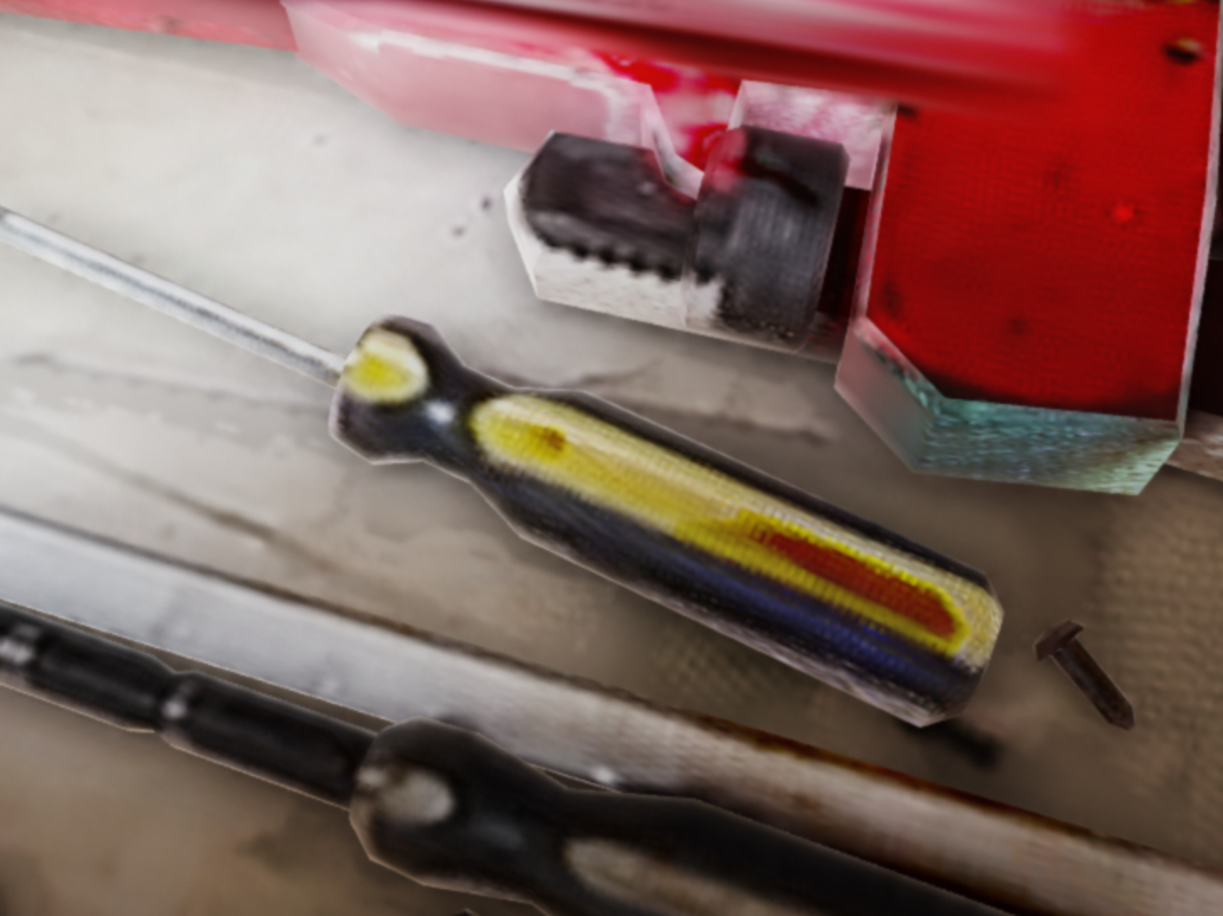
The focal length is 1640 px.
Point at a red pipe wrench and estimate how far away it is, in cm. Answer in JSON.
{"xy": [920, 123], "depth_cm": 21.2}
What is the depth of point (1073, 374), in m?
0.197
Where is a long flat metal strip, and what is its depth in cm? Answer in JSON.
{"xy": [514, 714], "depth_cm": 20.9}
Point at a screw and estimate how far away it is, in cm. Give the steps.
Location: (1065, 635)
Opposite edges: (1046, 630), (1133, 707)
Apparent size = √((1133 − 1046)² + (707 − 630)²) = 116 px
True size ≈ 1.4 cm
Distance = focal length × true size / apparent size = 1640 × 1.4 / 116 = 19.8 cm
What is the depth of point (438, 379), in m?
0.212
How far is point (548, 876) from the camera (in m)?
0.187
